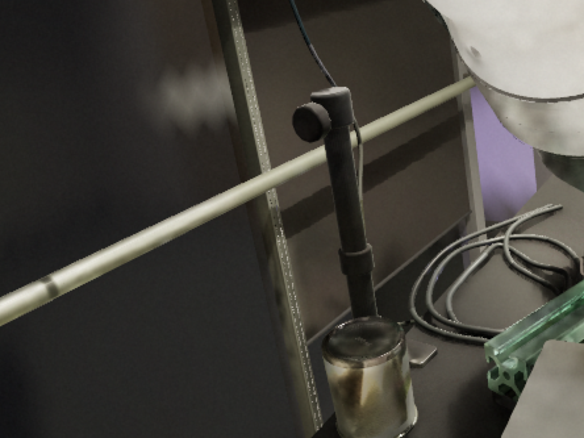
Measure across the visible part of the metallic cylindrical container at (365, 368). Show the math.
Real size: about 5.8 cm
Edge pixels: (330, 390), (410, 374)
Size in the image = sqrt((410 - 330)^2 + (390 - 374)^2) = 82 px
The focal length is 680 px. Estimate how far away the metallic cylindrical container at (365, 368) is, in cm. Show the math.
Distance = focal length * real size / size in the image = 680 * 5.8 / 82 = 48.1 cm
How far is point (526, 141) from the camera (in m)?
0.276
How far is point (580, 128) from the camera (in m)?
0.246
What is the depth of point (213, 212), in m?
1.231
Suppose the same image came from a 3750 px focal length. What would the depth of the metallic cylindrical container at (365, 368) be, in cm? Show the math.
Distance = focal length * real size / size in the image = 3750 * 5.8 / 82 = 265.2 cm
